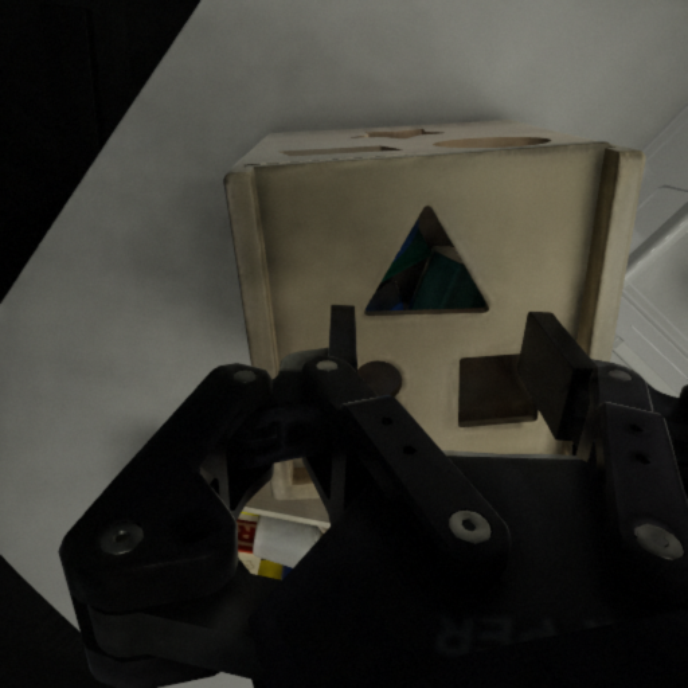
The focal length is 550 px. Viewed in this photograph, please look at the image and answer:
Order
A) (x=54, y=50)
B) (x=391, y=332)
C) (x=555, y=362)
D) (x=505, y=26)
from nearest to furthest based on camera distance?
1. (x=555, y=362)
2. (x=391, y=332)
3. (x=505, y=26)
4. (x=54, y=50)

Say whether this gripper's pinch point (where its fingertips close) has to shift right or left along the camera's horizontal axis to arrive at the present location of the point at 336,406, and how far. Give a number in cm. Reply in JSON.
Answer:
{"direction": "left", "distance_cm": 3.1}

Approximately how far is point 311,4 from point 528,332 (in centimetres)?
21.7

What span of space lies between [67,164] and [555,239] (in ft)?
3.05

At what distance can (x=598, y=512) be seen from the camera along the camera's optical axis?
89 millimetres

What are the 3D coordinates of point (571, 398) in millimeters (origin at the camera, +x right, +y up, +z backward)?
(57, -14, -136)

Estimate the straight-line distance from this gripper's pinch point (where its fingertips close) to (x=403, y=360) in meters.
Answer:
0.05

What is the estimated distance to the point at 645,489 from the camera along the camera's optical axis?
0.277 ft

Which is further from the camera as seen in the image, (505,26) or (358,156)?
(505,26)

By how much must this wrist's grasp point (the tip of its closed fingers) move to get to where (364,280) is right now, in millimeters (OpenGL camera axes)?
(-21, 21, -32)

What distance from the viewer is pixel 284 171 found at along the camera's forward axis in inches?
7.41

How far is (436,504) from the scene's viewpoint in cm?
7.9

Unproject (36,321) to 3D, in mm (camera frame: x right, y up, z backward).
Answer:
(-199, 14, -353)

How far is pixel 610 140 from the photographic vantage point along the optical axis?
0.31 metres

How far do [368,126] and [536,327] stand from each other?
0.19 m

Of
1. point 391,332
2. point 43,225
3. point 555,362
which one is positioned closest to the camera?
point 555,362

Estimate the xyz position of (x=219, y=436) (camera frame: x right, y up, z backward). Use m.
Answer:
(-0.023, -0.017, -0.100)

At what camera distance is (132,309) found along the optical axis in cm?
35.1

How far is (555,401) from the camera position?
0.14 meters

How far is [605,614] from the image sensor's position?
71 millimetres

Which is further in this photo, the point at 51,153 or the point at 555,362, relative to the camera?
the point at 51,153

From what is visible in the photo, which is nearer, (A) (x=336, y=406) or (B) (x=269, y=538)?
(A) (x=336, y=406)

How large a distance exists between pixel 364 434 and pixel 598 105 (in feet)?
0.95

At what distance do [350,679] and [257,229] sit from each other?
0.486 feet

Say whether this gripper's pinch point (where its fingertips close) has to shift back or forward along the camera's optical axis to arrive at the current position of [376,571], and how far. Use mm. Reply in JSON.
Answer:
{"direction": "back", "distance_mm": 97}

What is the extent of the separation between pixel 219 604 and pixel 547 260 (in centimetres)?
17.1

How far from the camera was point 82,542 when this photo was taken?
0.248 feet
